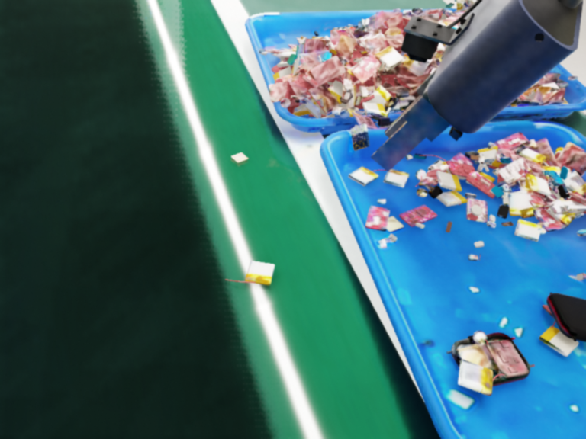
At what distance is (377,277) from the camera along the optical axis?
0.429 m

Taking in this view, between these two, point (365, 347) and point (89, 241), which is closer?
point (365, 347)

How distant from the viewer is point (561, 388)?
0.394 metres

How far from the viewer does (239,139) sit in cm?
60.6

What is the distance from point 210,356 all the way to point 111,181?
0.208m

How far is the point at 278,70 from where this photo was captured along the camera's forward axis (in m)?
0.664

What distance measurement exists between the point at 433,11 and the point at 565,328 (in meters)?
0.459

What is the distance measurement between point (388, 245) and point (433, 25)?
16.7cm

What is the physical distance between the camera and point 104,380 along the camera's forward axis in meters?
0.390

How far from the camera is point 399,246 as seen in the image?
1.599 feet

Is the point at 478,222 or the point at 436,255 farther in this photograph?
the point at 478,222

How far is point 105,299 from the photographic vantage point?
44.1 centimetres

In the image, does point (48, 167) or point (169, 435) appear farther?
point (48, 167)

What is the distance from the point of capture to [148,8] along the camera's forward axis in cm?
83.0

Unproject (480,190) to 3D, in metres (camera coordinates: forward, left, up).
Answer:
(0.543, -0.160, 0.025)

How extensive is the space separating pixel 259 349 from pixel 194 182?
0.619 feet

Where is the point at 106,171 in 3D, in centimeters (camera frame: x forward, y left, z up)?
(55.3, 16.3, 4.2)
